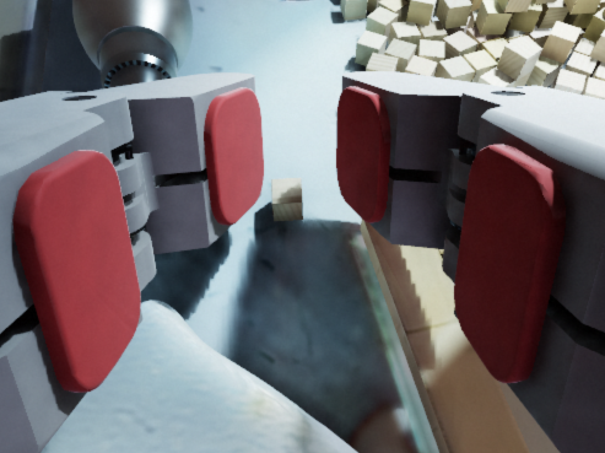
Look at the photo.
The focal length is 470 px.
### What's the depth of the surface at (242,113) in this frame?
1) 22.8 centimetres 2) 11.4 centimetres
2)

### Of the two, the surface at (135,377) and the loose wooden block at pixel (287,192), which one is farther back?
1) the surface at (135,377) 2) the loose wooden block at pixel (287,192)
2)

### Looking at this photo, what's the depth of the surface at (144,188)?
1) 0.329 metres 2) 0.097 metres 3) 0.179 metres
2)

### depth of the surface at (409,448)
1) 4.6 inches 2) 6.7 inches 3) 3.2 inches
1)

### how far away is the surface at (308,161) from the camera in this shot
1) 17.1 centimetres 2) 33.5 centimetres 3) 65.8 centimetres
1)

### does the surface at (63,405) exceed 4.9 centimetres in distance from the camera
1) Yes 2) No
1)

